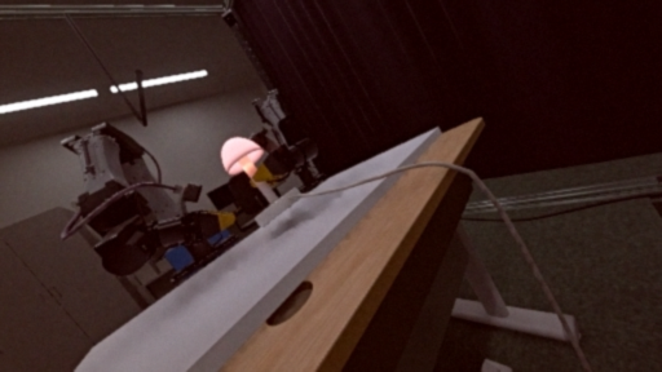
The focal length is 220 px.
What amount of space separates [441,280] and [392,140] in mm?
1577

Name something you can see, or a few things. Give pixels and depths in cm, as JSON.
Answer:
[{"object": "table lamp", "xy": [245, 150], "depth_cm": 44.8}]

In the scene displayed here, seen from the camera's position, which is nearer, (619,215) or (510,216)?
(619,215)

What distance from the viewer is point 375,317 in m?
0.219

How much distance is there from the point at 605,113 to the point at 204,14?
2517 millimetres

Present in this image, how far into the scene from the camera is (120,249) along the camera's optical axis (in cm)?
36.2

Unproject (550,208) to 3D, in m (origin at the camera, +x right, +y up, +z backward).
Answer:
(0.970, -0.100, -0.952)

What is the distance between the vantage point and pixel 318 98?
7.411 feet

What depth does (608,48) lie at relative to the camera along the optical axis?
85.3 centimetres

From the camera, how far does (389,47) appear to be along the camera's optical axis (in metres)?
1.506

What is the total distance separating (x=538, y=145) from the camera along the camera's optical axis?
1179 millimetres

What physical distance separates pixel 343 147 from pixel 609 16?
6.041 ft

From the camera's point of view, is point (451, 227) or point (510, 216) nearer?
point (451, 227)

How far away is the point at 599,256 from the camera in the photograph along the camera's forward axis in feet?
2.211

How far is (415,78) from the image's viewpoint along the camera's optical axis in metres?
1.502

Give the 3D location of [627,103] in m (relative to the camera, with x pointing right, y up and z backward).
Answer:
(1.228, 0.340, -0.890)

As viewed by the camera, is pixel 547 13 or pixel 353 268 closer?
pixel 353 268

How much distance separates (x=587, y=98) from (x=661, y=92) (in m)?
0.184
